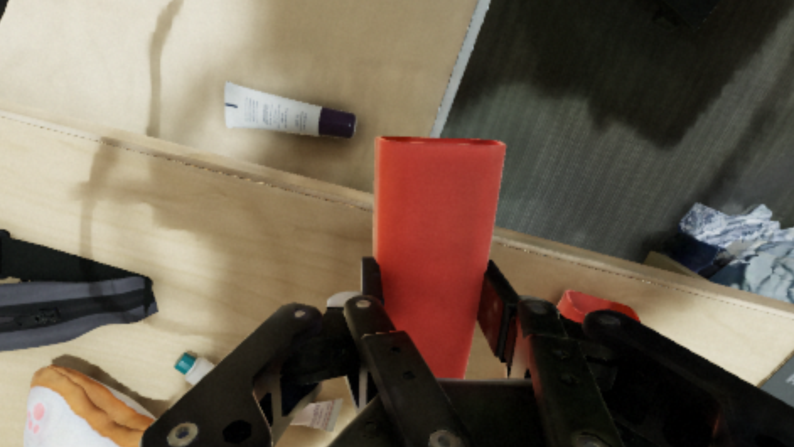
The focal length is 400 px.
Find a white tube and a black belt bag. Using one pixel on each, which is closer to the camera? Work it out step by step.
White tube: at (273, 117), depth ≈ 24.9 cm
Black belt bag: at (49, 311), depth ≈ 22.0 cm
Comparison: 22.0 < 24.9
Answer: black belt bag
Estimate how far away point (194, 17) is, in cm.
24.3
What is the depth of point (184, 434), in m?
0.076
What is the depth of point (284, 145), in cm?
27.0
